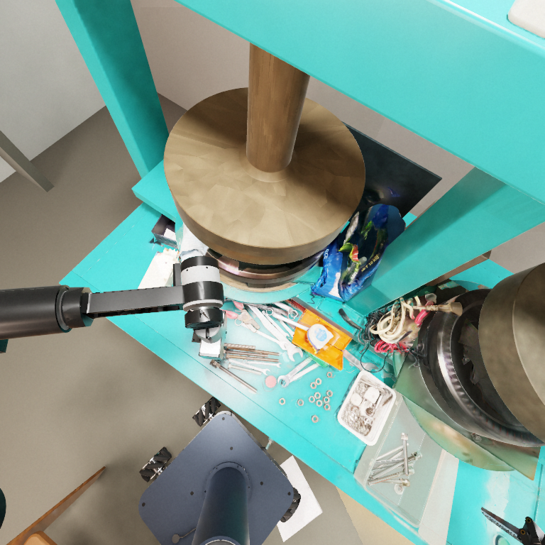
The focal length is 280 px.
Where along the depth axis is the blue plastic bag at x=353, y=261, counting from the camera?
Its depth is about 67.0cm.
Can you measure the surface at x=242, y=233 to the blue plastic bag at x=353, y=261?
Straight line: 30.1cm.
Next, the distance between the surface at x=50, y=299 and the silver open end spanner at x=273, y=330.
Just about 57.5cm.
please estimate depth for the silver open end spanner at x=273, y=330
Estimated at 84.0cm.
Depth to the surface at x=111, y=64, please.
Looks like 57.8cm.
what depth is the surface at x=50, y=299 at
Its depth is about 36.2cm.
